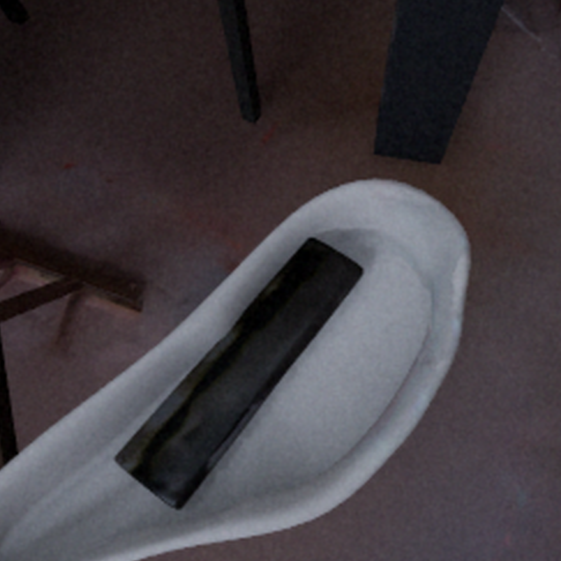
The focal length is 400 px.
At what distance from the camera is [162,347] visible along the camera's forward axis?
0.42 m

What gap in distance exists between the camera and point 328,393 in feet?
1.50

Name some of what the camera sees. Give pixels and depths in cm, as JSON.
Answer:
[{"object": "long black packet", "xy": [287, 319], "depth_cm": 46.3}]

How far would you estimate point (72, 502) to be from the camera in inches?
16.79

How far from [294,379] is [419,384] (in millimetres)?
149

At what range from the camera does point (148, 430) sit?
1.388 feet

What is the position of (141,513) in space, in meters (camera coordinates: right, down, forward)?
(-0.124, 0.244, 0.414)

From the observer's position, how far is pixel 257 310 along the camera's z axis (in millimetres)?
475

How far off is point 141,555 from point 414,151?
2.561ft

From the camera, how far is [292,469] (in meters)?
0.42

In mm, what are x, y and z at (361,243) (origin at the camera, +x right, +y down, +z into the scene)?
(129, -38, 546)

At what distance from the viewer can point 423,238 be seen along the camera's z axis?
47.9 cm

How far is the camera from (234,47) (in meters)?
0.78
